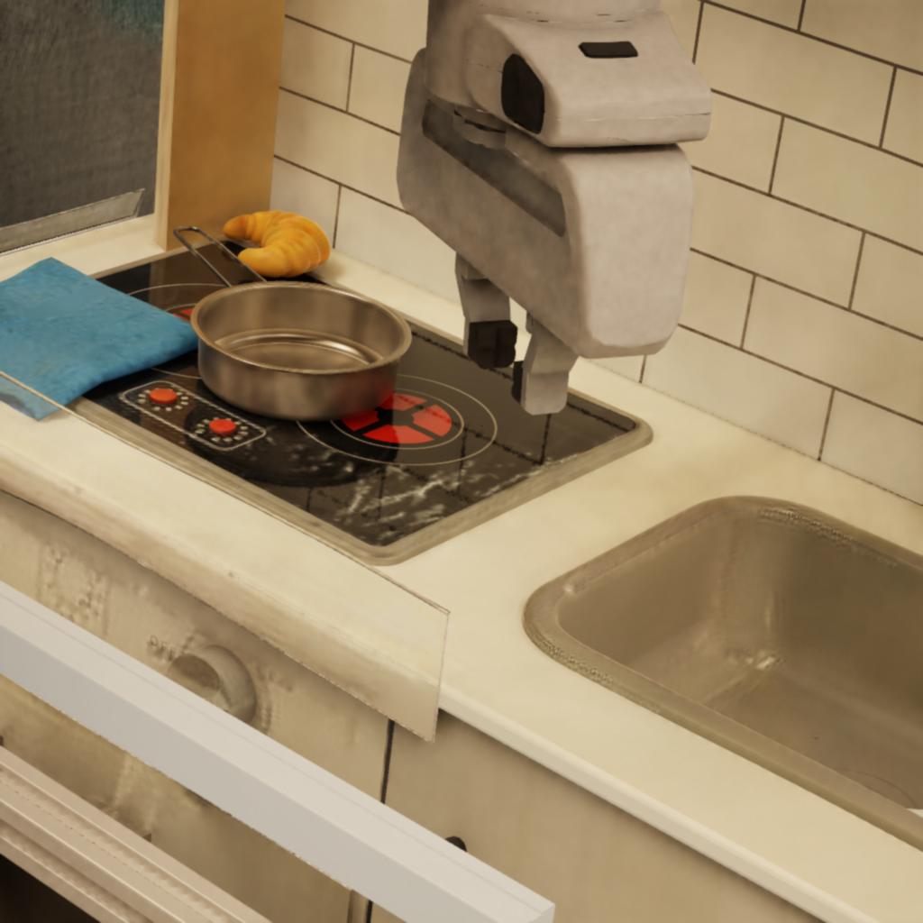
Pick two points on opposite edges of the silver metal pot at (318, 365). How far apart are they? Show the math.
Real span ≈ 9.7 cm
Opposite edges: (193, 307), (393, 388)
Apparent span = √((393 - 193)² + (388 - 307)²) = 216 px
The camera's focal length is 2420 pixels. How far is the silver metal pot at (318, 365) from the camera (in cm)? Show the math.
Distance from the camera = focal length · real span / apparent span = 2420 · 9.7 / 216 = 108.7 cm
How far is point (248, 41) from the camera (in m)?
1.207
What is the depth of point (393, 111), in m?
1.193
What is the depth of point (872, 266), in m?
1.041
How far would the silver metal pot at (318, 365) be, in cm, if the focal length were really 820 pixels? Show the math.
Distance from the camera = focal length · real span / apparent span = 820 · 9.7 / 216 = 36.8 cm
